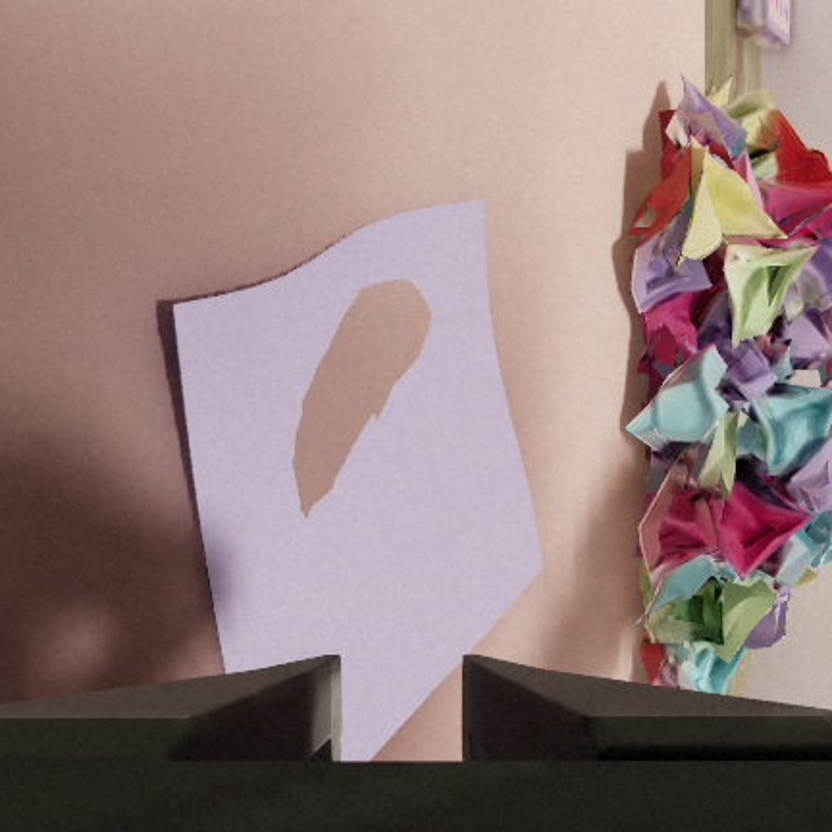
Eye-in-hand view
Query: Which is closer to the gripper's fingertips, the spot at pixel x=626, y=468 or the lilac square paper sheet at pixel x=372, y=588?
A: the lilac square paper sheet
B: the spot at pixel x=626, y=468
Result: A
Query: In a straight line, how far is the spot at pixel x=195, y=470 from the fingertips?
A: 3.5 centimeters
B: 5.9 centimeters
Result: B
Query: How much does the wrist need to advance for the fingertips to be even with the spot at pixel x=551, y=212?
A: 40.6 centimeters
B: 20.4 centimeters
Result: B
Query: Distance and direction, both horizontal and vertical, from the gripper's aim to the spot at pixel x=551, y=212?
A: right: 5.5 centimeters, up: 9.2 centimeters
B: left: 5.5 centimeters, down: 9.2 centimeters
C: right: 5.5 centimeters, down: 9.2 centimeters
D: left: 5.5 centimeters, up: 9.2 centimeters
Result: A
